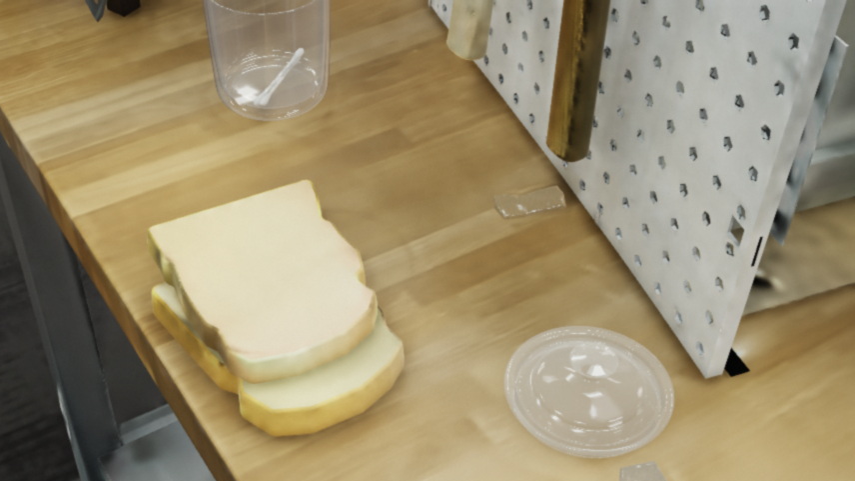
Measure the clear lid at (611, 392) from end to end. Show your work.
Actual size ≈ 9.3 cm
Edge pixels: (504, 392), (674, 392)
Apparent size = 674 - 504 = 170 px
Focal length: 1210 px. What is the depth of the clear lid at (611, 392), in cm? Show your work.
Depth = focal length × actual size / apparent size = 1210 × 9.3 / 170 = 66.2 cm
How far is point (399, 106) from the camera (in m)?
0.88
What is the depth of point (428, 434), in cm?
66.7
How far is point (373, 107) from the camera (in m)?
0.88
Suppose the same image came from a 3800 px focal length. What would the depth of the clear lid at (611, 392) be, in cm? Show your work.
Depth = focal length × actual size / apparent size = 3800 × 9.3 / 170 = 207.9 cm
